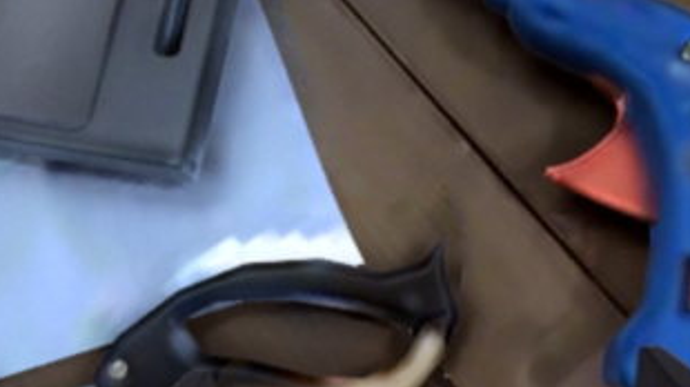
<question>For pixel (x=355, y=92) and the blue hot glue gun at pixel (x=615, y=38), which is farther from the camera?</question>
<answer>It's pixel (x=355, y=92).</answer>
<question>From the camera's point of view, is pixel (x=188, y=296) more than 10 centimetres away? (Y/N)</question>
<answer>Y</answer>
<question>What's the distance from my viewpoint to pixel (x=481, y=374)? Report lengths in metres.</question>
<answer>Roughly 0.202 metres from the viewpoint.</answer>
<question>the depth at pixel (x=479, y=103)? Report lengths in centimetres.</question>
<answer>It's roughly 22.0 centimetres from the lens.</answer>
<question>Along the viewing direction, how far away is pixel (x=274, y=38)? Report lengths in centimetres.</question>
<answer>That's 23.1 centimetres.</answer>
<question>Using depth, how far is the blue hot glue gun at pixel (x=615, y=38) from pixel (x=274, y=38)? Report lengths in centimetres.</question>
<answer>The distance is about 10.1 centimetres.</answer>
